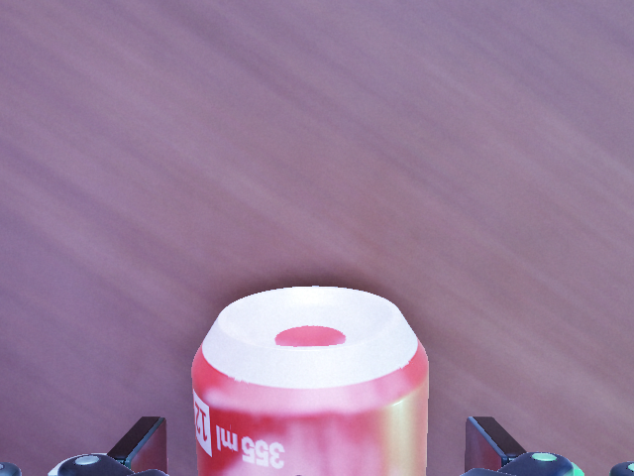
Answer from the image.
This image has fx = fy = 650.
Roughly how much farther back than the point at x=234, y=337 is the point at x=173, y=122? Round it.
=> 0.04 metres
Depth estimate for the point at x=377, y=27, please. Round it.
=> 0.19 metres
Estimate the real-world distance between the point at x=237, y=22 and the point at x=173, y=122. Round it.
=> 0.04 metres
